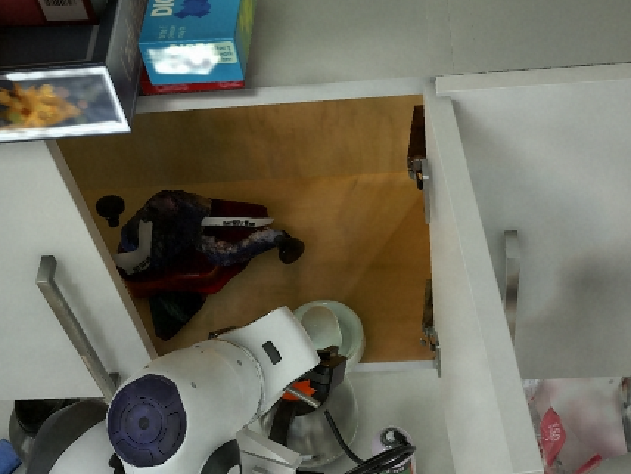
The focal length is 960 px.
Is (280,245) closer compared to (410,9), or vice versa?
(410,9)

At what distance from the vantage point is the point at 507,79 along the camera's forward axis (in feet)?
2.478

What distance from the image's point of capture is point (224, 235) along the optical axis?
1.206 meters

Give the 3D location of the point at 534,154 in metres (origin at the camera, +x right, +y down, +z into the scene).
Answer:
(0.185, -0.070, 0.807)

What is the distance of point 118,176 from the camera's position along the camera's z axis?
132.4 centimetres

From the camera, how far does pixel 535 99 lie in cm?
75.8

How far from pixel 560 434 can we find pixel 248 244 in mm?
594

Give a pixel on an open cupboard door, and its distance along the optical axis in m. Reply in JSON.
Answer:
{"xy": [485, 374], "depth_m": 0.619}

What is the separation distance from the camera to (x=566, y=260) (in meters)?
0.922

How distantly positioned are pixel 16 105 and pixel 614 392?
1.122m

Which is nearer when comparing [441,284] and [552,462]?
[441,284]

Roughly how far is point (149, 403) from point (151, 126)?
56.7 centimetres

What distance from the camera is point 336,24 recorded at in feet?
2.696

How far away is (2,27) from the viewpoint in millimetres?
749

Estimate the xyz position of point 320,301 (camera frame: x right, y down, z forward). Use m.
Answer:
(0.006, 0.078, 1.154)

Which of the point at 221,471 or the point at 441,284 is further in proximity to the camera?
the point at 441,284

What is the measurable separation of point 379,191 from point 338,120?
0.118 meters

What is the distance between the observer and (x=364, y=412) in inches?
64.13
